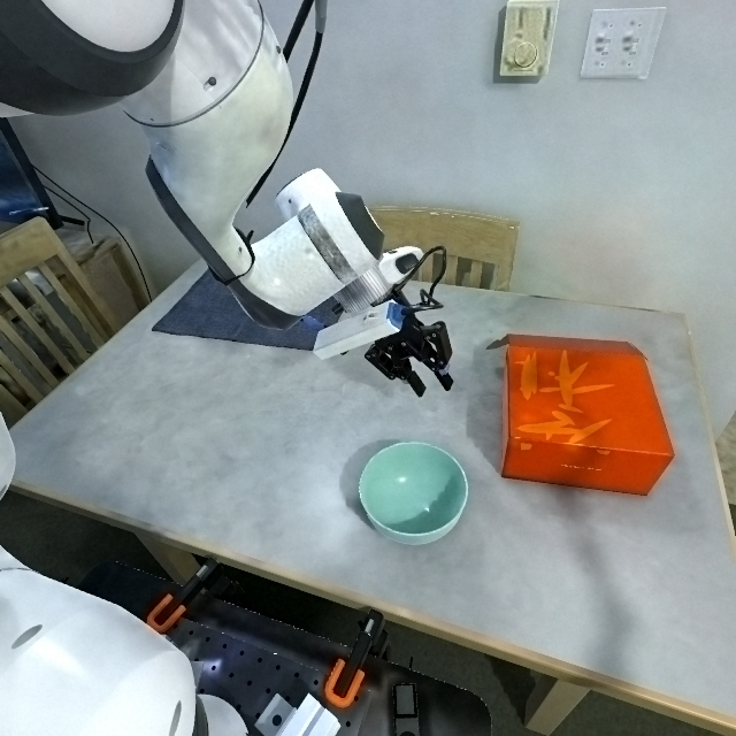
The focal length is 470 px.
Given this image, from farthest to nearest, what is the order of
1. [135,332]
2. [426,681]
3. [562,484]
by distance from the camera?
[135,332] → [562,484] → [426,681]

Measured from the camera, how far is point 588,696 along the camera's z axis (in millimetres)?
1143

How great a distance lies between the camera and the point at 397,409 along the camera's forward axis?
0.86m

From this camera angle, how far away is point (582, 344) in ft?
2.70

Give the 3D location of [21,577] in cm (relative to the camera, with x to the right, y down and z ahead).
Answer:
(-18.6, 11.3, 25.4)

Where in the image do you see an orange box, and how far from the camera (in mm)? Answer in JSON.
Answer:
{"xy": [607, 434], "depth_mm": 657}

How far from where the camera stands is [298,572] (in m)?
0.65

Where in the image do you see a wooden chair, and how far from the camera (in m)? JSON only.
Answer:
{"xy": [16, 253], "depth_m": 1.222}

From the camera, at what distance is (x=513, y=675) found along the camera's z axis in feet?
3.89

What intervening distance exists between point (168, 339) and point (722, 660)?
3.534 feet

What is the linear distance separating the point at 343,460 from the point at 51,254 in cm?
107.7

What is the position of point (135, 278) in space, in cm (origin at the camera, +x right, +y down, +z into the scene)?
(-81.2, -31.1, 165.0)

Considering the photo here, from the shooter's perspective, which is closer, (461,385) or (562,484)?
(562,484)

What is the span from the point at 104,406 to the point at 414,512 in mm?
640

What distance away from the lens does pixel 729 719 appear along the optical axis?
0.50 metres

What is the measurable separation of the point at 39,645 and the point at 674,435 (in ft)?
2.80

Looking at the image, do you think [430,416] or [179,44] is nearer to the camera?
[179,44]

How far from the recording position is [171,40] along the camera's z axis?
0.17m

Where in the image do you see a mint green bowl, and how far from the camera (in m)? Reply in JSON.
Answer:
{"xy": [408, 473], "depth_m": 0.731}

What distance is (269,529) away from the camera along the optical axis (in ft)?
2.31
